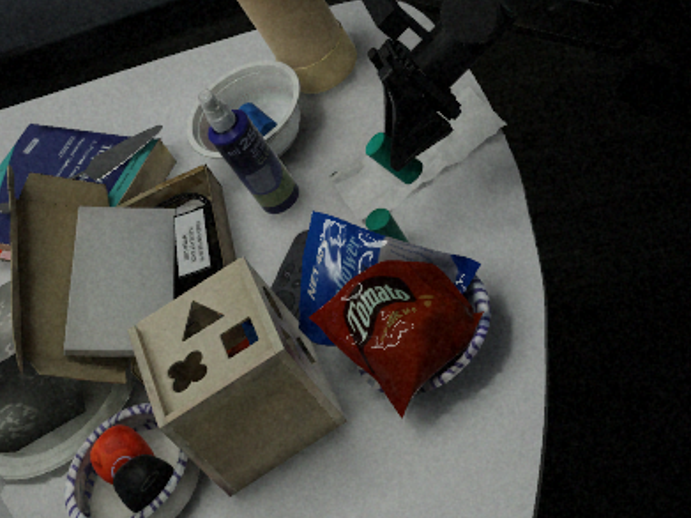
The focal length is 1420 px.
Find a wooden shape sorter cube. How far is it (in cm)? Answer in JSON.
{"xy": [294, 395], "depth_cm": 139.4}
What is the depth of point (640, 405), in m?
2.228
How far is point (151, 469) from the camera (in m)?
1.435
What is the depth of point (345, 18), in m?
1.896
